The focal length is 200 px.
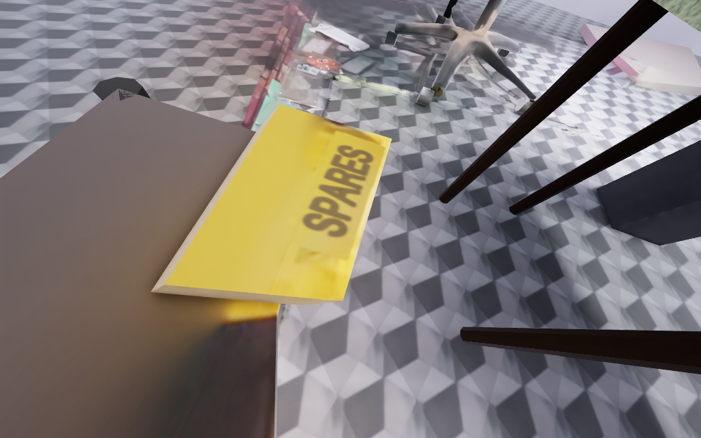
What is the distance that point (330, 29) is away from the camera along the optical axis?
2.694 feet

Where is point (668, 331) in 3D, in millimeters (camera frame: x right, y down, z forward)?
(246, 87, 157)

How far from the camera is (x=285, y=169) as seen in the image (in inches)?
4.70

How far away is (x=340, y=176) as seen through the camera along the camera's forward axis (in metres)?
0.124

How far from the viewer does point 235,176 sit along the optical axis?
111 millimetres

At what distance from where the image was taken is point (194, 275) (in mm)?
86

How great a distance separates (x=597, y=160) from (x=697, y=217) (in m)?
0.362

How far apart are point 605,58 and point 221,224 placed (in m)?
0.412

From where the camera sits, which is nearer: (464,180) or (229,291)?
(229,291)

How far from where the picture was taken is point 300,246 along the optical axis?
0.100 meters

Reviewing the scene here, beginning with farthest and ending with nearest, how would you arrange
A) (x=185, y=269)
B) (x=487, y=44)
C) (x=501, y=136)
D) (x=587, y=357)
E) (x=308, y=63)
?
(x=487, y=44) > (x=308, y=63) > (x=501, y=136) > (x=587, y=357) > (x=185, y=269)

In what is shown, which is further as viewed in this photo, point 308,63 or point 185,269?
point 308,63

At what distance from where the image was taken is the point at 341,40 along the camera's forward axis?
0.801 meters

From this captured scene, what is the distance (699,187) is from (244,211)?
85.7cm

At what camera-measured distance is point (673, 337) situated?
152 mm

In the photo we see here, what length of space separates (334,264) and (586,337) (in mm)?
275

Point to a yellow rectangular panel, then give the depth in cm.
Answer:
(292, 222), 10.5 cm

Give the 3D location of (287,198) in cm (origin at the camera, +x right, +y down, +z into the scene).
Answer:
(-3.4, -1.1, 11.1)
